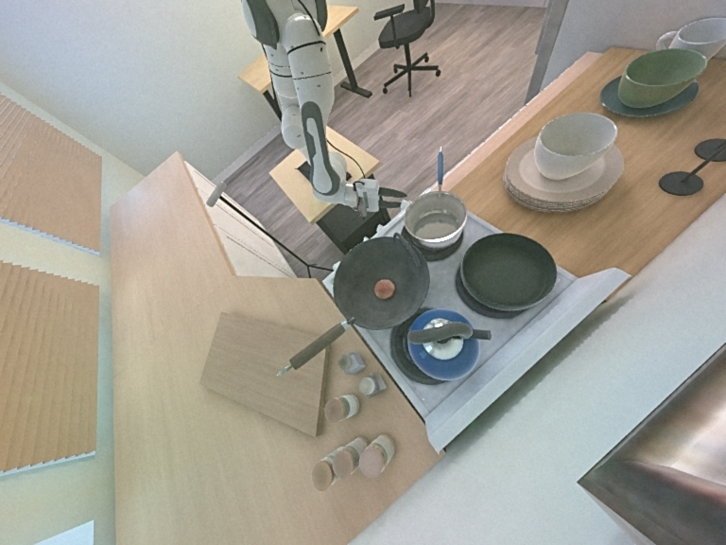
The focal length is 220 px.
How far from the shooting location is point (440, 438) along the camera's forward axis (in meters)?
0.423

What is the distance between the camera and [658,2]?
0.683 meters

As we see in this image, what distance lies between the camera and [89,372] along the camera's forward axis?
89.7cm

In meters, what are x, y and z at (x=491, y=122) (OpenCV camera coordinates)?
(1.128, -1.320, 1.981)

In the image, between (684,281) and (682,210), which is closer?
(684,281)

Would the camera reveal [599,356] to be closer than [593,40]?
Yes

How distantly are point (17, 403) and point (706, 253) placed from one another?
1.689 m

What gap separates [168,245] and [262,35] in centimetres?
109.1

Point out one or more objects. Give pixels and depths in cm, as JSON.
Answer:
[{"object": "green bowl", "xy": [661, 72], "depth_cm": 66.7}, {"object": "wok", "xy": [351, 303], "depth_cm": 65.6}, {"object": "white bowl", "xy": [579, 144], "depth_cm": 61.2}, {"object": "dark pan", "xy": [492, 258], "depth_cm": 60.6}, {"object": "silver metal pot", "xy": [438, 229], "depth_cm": 69.6}]

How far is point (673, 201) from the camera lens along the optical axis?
56.5 cm

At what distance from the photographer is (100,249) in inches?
54.82

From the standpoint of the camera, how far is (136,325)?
3.325 ft

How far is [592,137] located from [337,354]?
0.897m

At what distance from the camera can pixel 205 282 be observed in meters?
0.977

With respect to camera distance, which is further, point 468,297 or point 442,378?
point 468,297

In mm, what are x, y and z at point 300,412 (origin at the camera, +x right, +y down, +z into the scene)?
(-168, 373, 601)

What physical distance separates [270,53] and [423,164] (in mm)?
1621

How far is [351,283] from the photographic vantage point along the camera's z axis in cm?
68.8
